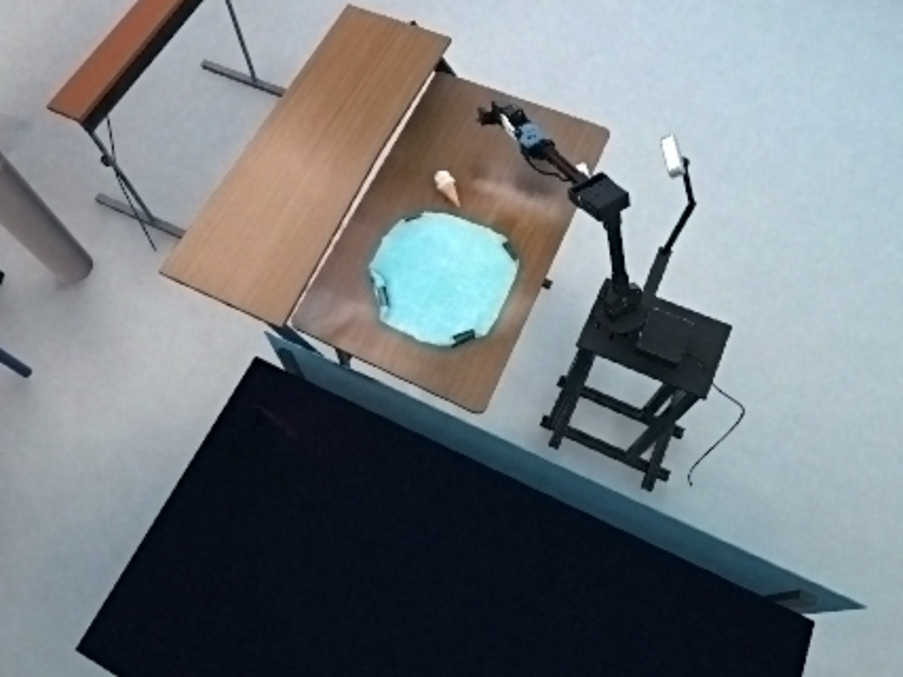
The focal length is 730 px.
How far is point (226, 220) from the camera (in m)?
1.581
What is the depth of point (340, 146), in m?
1.654
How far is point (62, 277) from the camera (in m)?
2.483
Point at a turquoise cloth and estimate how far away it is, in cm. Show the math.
Pixel: (429, 300)
Endpoints: (377, 250), (501, 306)
Apparent span = √((501 − 377)² + (306 − 250)²) = 136 px
Real span ≈ 30.9 cm
Distance from the camera = focal length × real span ÷ apparent span = 730 × 30.9 ÷ 136 = 165.9 cm
